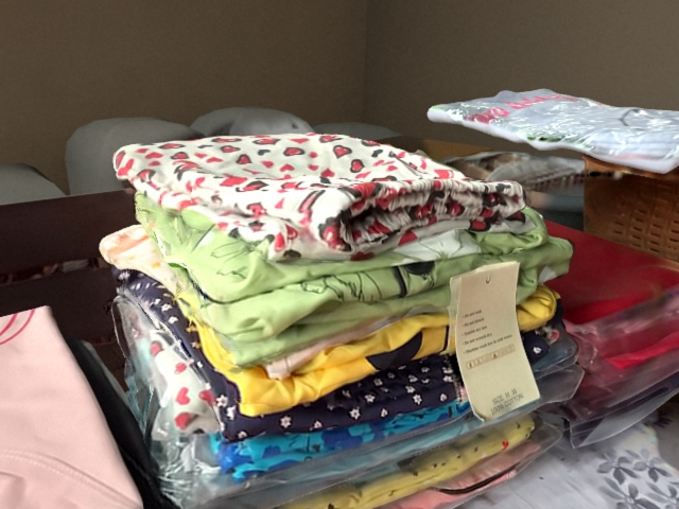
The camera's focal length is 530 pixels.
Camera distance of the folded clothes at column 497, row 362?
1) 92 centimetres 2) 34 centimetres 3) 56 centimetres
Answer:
2
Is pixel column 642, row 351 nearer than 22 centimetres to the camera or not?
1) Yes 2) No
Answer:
2
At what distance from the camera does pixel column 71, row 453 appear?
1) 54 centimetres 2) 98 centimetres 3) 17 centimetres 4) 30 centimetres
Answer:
4
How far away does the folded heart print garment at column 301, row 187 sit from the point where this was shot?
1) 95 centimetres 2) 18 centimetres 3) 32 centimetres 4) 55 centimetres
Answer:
3
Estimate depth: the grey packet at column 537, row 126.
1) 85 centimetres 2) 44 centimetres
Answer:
2
